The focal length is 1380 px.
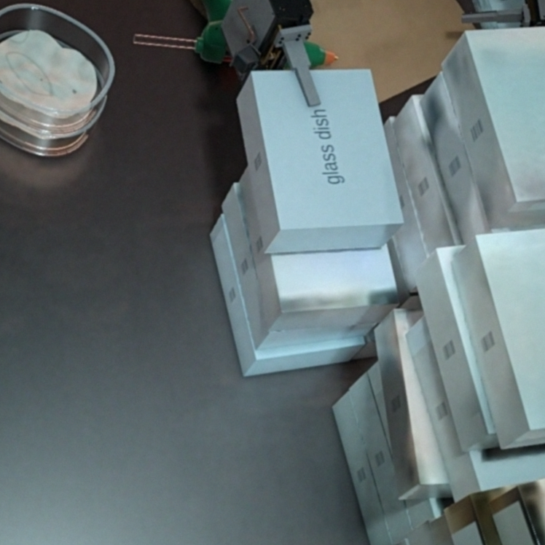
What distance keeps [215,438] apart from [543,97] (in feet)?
1.827

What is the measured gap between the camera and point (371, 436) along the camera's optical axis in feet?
5.138

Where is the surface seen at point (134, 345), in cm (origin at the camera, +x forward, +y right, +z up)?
(163.1, -16.3, -8.7)

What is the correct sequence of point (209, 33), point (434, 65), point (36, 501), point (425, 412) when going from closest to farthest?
point (425, 412) < point (36, 501) < point (209, 33) < point (434, 65)

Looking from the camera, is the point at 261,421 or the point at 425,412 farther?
the point at 261,421

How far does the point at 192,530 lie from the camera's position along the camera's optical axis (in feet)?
5.131

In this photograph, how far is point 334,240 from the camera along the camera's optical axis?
1.486 meters

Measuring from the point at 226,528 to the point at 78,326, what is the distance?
292 mm

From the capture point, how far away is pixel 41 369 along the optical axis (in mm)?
1590

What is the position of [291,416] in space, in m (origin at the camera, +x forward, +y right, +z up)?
(1.650, 0.022, -0.172)

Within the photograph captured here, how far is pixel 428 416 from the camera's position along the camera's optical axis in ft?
4.622

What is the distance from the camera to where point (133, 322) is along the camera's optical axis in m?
1.643

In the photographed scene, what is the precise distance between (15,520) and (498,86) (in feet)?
2.285

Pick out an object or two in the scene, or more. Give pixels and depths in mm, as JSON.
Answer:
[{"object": "box", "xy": [316, 192], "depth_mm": 1459}, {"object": "clear round container", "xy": [50, 76], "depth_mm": 1660}]

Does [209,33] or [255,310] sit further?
[209,33]

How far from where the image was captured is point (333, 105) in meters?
1.506

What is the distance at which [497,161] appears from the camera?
132.7cm

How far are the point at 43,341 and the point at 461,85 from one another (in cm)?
57.2
